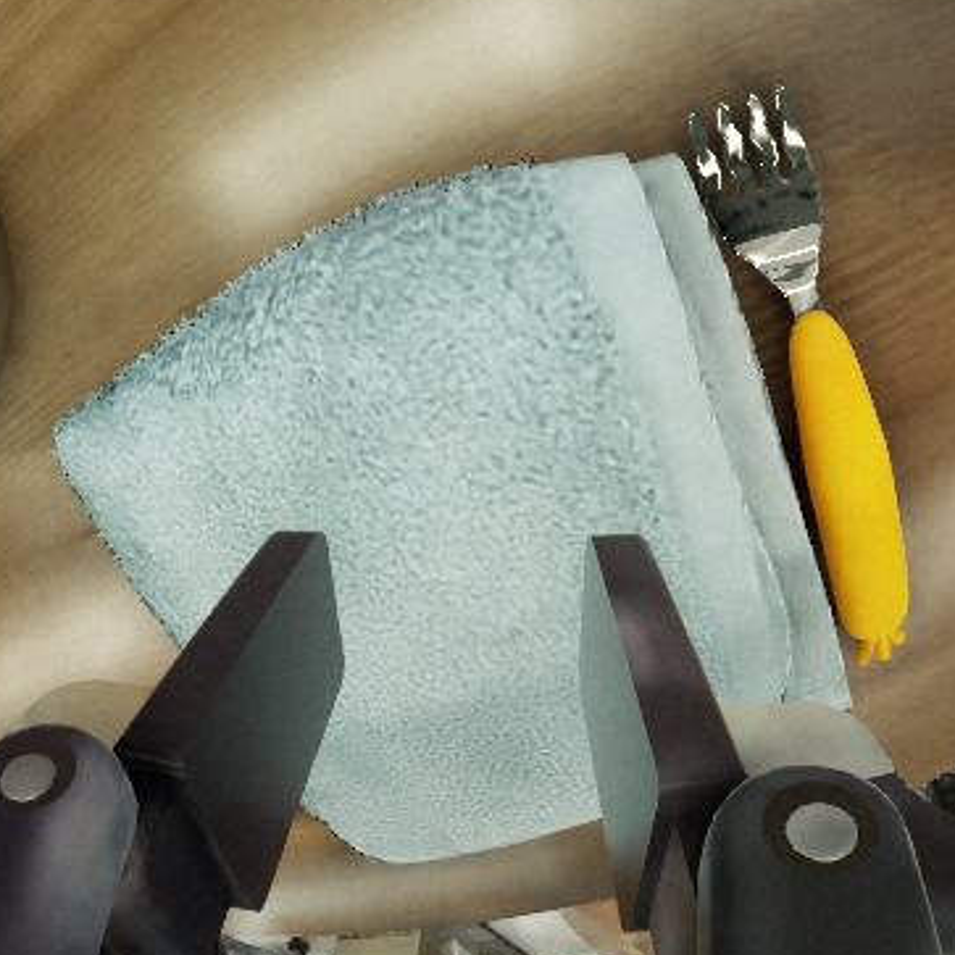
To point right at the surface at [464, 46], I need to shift 5 millimeters left and 86 millimeters up.
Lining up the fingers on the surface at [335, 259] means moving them 27 millimeters left and 39 millimeters up.
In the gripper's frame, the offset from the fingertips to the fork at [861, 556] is 91 millimeters right, 28 millimeters down and 58 millimeters forward.
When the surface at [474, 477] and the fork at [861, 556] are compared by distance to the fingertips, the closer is the surface at [474, 477].
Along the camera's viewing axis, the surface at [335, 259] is 112 millimeters out.
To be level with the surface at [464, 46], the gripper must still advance 78 millimeters.
